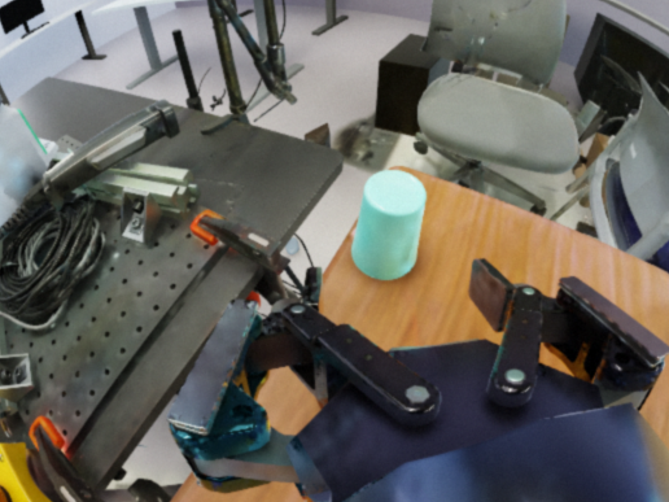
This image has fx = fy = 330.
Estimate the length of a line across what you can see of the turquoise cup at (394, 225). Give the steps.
Real size ≈ 4.0 cm
Edge pixels: (358, 219), (419, 230)
Size in the image = sqrt((419 - 358)^2 + (230 - 219)^2) = 62 px
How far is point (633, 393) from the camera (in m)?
0.053
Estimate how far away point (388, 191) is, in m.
0.193
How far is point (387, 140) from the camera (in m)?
1.567
